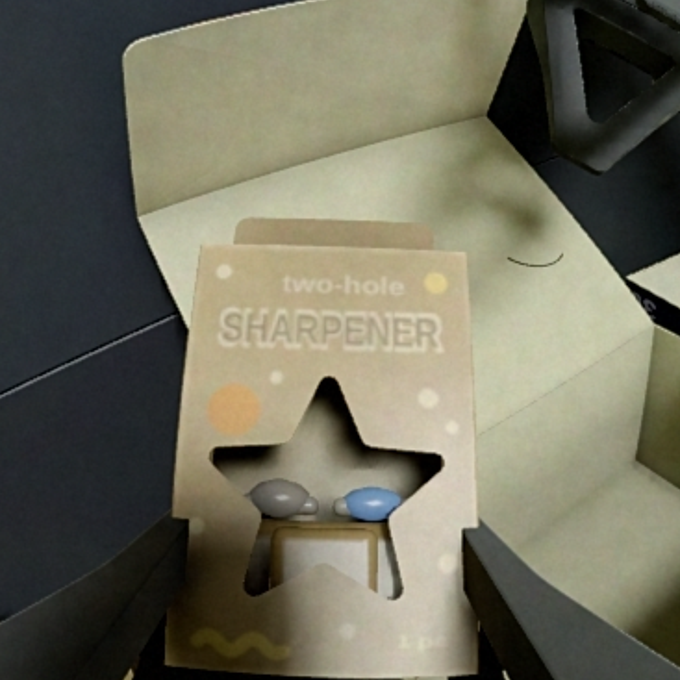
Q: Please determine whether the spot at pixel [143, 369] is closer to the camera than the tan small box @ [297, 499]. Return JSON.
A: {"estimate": false}
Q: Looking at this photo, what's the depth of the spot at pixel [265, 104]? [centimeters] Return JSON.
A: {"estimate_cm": 24.0}
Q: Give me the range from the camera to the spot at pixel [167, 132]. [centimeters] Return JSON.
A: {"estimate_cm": 22.3}
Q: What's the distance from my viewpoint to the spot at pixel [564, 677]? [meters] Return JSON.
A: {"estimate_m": 0.055}
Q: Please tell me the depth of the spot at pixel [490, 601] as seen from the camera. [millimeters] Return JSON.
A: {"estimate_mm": 79}
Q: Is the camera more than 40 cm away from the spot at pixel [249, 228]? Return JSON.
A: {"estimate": false}
